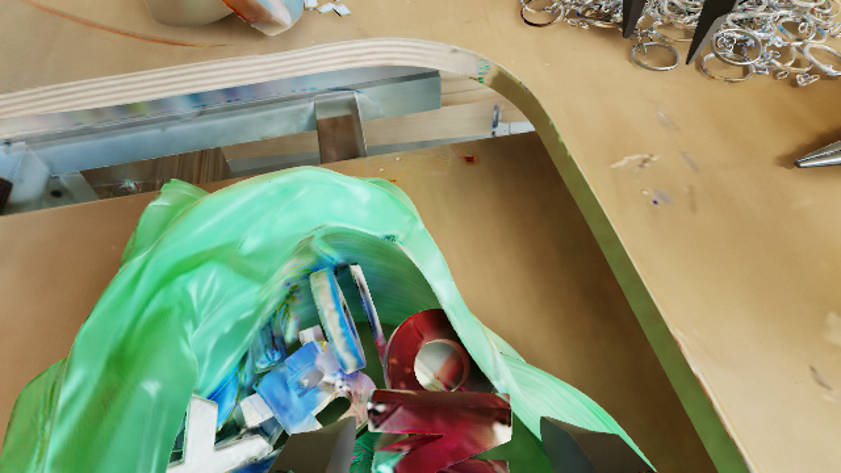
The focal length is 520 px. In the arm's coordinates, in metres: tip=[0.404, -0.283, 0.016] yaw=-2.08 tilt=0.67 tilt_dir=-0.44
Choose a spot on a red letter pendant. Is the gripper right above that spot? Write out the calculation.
Red letter pendant: pixel (451, 443)
Going straight down, the gripper lands at: (448, 434)
Gap right in the image ≈ 0.001 m
Gap up in the image ≈ -0.002 m
Image right, in the arm's axes = (cos(yaw), sin(yaw)) = (cos(-2.08), sin(-2.08)) = (-0.487, -0.873)
Image up, in the arm's axes = (-sin(yaw), cos(yaw)) = (0.873, -0.487)
Move = gap right × image right + gap up × image up = 0.001 × (-0.487, -0.873) + (-0.002) × (0.873, -0.487) = (-0.002, 0.000) m
Goal = tip + move = (0.404, -0.283) + (-0.002, 0.000) = (0.402, -0.283) m
Distance to move = √((-0.002)² + 0.000²) = 0.002 m
Lined up (within 0.02 m)? 0.002 < 0.02, so yes
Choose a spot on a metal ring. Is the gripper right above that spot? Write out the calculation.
Metal ring: pixel (810, 57)
Going straight down, the gripper lands at: (448, 434)
Gap right in the image ≈ 0.183 m
Gap up in the image ≈ 0.172 m
Image right, in the arm's axes = (cos(yaw), sin(yaw)) = (cos(-2.08), sin(-2.08)) = (-0.487, -0.873)
Image up, in the arm's axes = (-sin(yaw), cos(yaw)) = (0.873, -0.487)
Move = gap right × image right + gap up × image up = 0.183 × (-0.487, -0.873) + 0.172 × (0.873, -0.487) = (0.061, -0.244) m
Goal = tip + move = (0.404, -0.283) + (0.061, -0.244) = (0.465, -0.527) m
Distance to move = √(0.061² + (-0.244)²) = 0.252 m
Lined up (within 0.02 m)? 0.252 ≥ 0.02, so no
